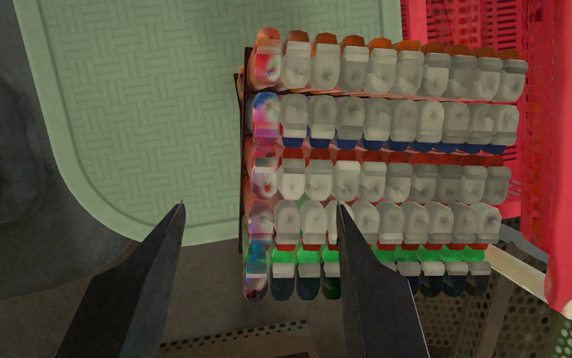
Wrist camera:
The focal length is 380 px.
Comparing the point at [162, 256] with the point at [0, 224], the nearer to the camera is the point at [162, 256].
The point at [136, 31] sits thirty-seven centimetres from the camera.
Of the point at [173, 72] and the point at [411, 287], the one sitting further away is the point at [173, 72].
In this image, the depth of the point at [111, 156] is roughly thirty-nine centimetres.
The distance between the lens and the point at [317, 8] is thirty-nine centimetres.
